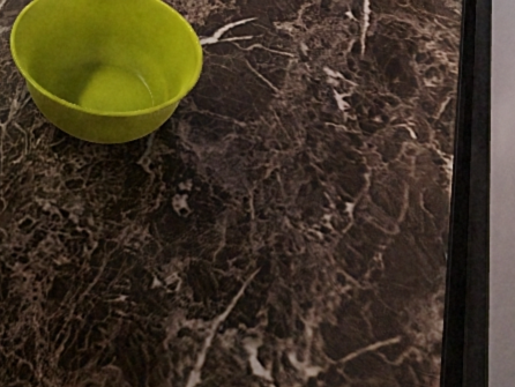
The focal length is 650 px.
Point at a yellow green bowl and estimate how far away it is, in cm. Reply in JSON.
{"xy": [159, 60], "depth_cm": 43.8}
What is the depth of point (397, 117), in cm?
47.9
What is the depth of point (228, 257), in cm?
38.2
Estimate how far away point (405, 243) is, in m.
0.413
